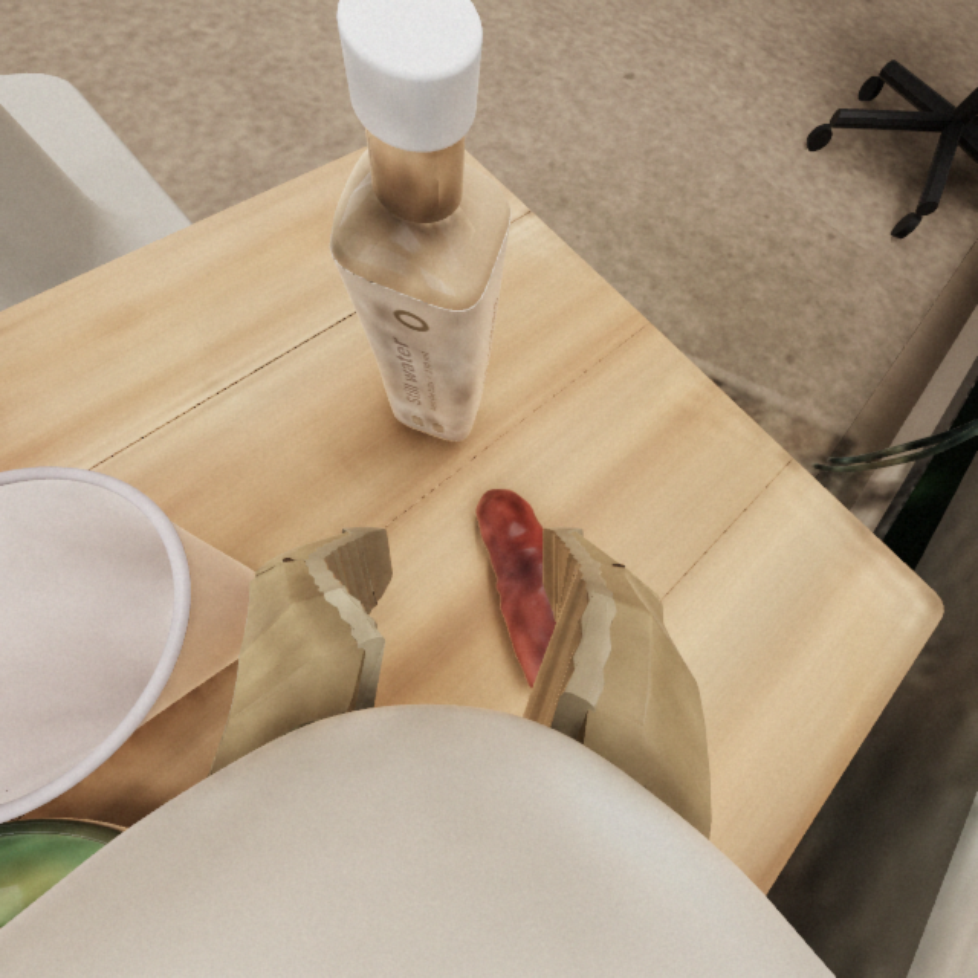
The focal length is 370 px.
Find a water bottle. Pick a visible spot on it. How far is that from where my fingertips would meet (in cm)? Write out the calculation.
Where the fingertips would meet: at (471, 552), depth ≈ 15.3 cm
Water bottle: at (457, 222), depth ≈ 11.4 cm
Ahead = object depth - fingertip depth = 11.4 - 15.3 = -3.9 cm
Right of the fingertips ≈ -0.2 cm
Down from the fingertips ≈ -10.7 cm
Straight-line distance = sqrt(ahead^2 + right^2 + down^2) = sqrt((-3.9)^2 + (-0.2)^2 + (-10.7)^2) = 11.4 cm
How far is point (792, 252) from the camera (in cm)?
99.8
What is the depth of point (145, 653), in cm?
19.3
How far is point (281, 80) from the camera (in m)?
1.008
